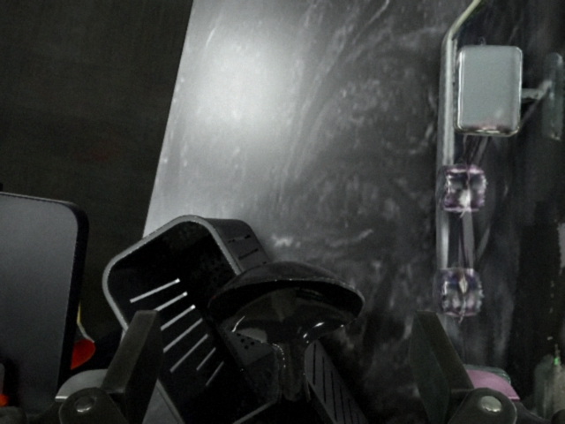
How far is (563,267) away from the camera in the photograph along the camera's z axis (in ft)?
0.530

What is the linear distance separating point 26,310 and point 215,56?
302mm

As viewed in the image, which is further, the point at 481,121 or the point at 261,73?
the point at 261,73

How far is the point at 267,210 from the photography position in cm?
32.2

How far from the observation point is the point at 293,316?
0.196 m

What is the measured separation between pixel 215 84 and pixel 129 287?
15.8 centimetres

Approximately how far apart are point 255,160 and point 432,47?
0.139 metres

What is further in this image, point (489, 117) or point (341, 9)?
point (341, 9)

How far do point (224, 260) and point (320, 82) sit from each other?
0.137m

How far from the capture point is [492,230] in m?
0.207

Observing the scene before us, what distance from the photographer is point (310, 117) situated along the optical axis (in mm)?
318

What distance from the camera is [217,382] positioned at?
0.886 feet

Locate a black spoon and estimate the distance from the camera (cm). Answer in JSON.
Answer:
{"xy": [313, 299], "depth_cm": 19.2}

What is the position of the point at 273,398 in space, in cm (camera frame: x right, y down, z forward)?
(-0.4, 8.5, 21.2)

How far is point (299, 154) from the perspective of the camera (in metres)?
0.319

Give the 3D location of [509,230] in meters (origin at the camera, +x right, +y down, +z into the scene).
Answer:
(0.093, 0.008, 0.190)

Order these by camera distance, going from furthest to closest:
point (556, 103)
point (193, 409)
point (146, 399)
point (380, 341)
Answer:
point (380, 341) > point (193, 409) > point (556, 103) > point (146, 399)

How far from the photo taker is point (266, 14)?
1.052 ft
